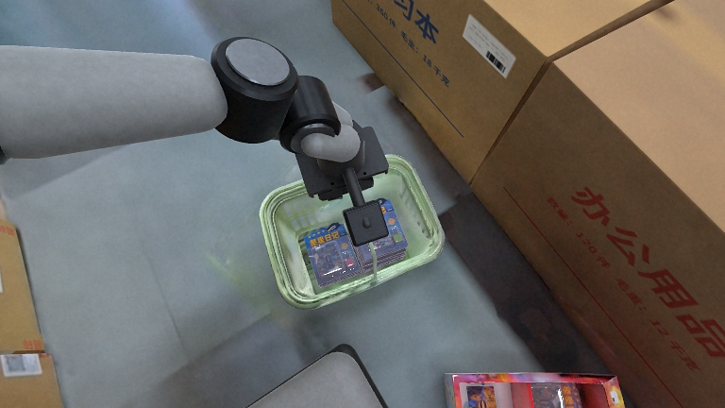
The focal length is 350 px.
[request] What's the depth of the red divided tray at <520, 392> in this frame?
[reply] about 66.8 cm
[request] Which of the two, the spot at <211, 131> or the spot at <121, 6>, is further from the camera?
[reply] the spot at <121, 6>
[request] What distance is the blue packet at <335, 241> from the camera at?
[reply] about 79.0 cm
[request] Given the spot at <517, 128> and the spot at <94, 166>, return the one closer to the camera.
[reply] the spot at <517, 128>
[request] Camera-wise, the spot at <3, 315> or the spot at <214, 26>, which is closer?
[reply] the spot at <3, 315>
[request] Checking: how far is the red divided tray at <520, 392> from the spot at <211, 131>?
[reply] about 94.8 cm
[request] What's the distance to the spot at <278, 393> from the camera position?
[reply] about 54.8 cm
